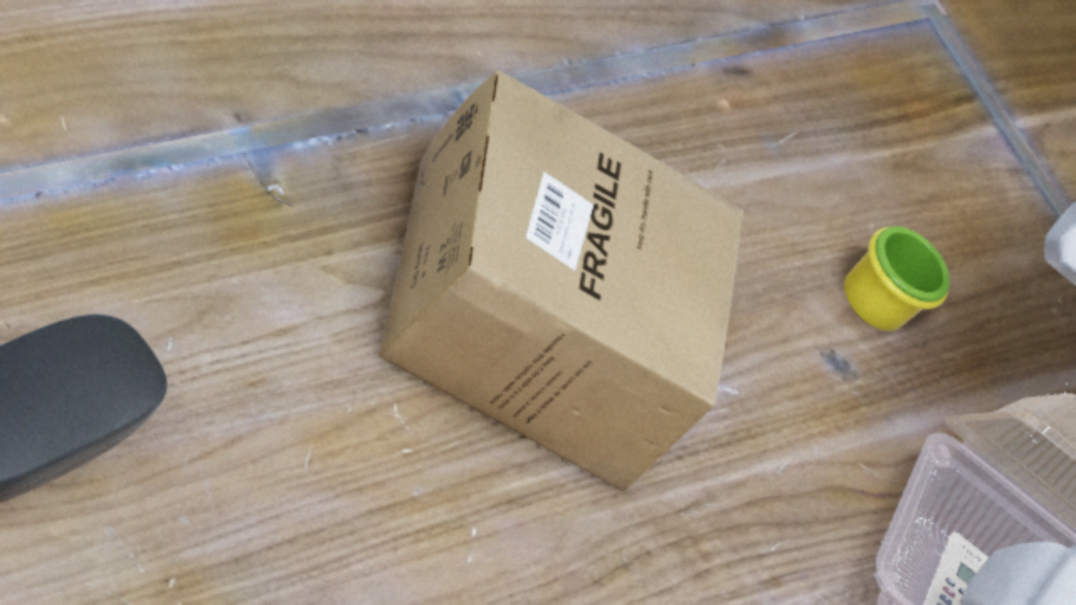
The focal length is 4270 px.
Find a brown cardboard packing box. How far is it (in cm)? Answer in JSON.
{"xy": [516, 220], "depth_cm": 216.8}
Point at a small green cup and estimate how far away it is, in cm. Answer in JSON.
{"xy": [920, 278], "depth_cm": 244.6}
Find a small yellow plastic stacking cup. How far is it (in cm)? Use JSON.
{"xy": [881, 303], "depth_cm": 241.8}
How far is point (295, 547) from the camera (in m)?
2.07
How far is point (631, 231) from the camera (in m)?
2.21
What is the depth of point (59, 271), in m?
2.09
